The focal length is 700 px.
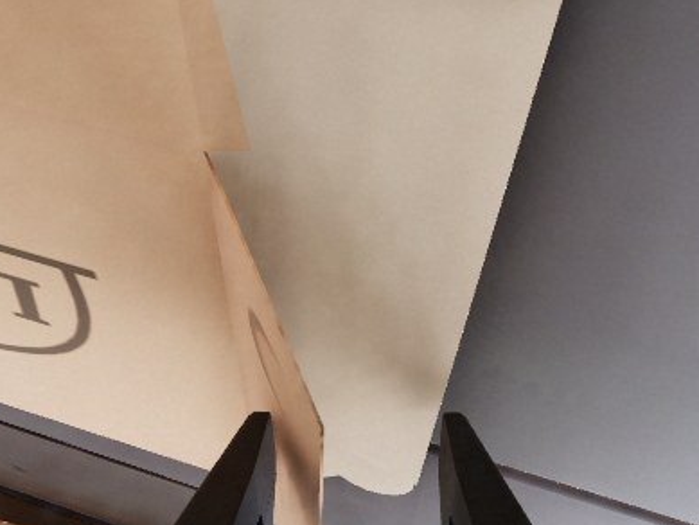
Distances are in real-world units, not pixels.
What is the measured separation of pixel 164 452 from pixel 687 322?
0.467 feet

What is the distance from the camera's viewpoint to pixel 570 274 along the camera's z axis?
93mm

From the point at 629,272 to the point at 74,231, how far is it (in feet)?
0.283

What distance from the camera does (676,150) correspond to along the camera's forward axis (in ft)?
0.239

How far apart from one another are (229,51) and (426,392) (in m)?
0.066

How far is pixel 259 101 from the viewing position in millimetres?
81

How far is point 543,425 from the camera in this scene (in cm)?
12.6

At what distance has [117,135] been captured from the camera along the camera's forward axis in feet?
0.311

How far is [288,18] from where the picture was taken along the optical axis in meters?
0.070

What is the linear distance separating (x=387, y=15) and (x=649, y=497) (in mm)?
112

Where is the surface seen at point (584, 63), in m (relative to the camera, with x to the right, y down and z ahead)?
(0.023, -0.020, 0.068)

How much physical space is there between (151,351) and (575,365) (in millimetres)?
83

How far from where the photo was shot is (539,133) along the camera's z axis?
77mm

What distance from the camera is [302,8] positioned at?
0.069 metres

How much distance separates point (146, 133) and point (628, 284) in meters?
0.066

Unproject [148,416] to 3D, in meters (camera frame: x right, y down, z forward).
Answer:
(-0.049, 0.037, 0.174)

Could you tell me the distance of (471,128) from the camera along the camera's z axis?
0.072 metres

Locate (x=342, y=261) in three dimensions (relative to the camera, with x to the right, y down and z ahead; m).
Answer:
(-0.001, 0.000, 0.099)
